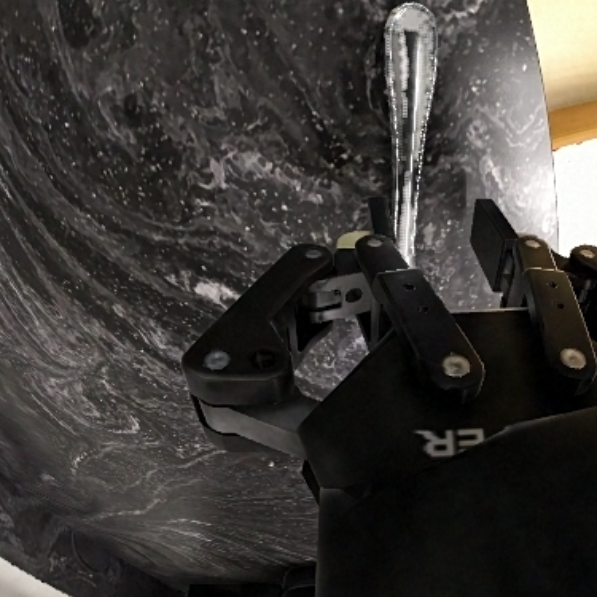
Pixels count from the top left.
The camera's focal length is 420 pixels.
| distance from the silver knife at 403,45 to the surface at 408,382 (cm) | 11.5 |
| the surface at 255,335–the surface at 569,210 distance (cm) | 32.8 |
| range to the silver knife at 403,45 (cm) | 12.5 |
| distance camera to the surface at 255,335 (cm) | 9.2 |
| farther from camera (the surface at 40,118 vs the surface at 31,223) | surface at 31,223 |
